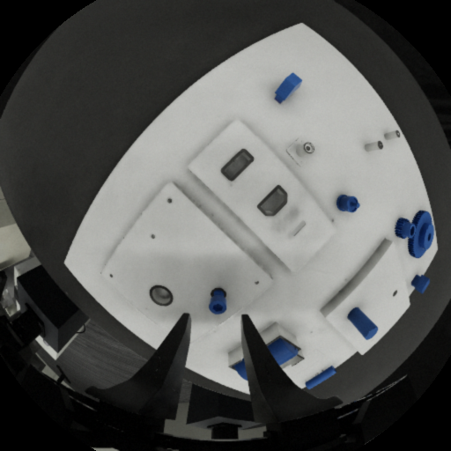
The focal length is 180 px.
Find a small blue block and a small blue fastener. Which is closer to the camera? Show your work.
Small blue block: at (289, 84), depth ≈ 9.0 cm
Small blue fastener: at (221, 306), depth ≈ 12.4 cm
Comparison: 9.0 < 12.4
Answer: small blue block
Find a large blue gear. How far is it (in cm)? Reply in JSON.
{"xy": [421, 236], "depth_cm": 12.3}
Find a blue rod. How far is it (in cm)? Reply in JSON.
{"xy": [326, 375], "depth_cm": 16.6}
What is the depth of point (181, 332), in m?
0.087
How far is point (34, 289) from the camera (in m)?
0.190
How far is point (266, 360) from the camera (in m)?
0.069
